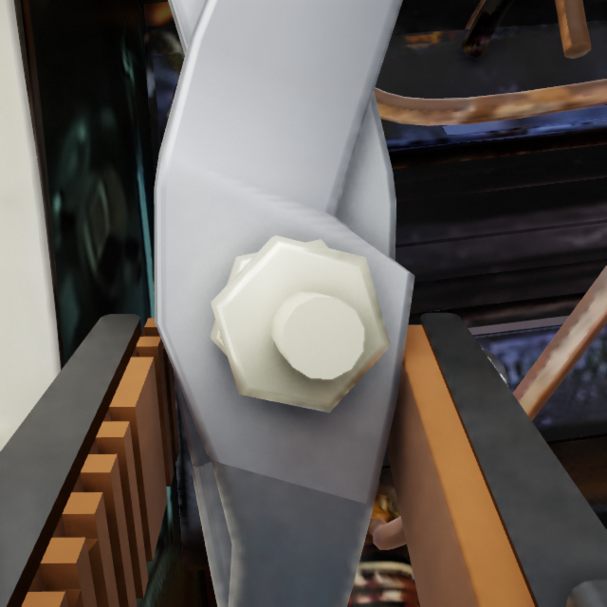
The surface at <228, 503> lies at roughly 6.0 cm from the camera.
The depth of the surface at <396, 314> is 6.1 cm.
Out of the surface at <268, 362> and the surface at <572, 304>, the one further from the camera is the surface at <572, 304>.
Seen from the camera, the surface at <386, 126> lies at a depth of 23.7 cm.
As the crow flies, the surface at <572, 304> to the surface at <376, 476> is 19.7 cm.
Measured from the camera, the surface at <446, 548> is 4.5 cm away.
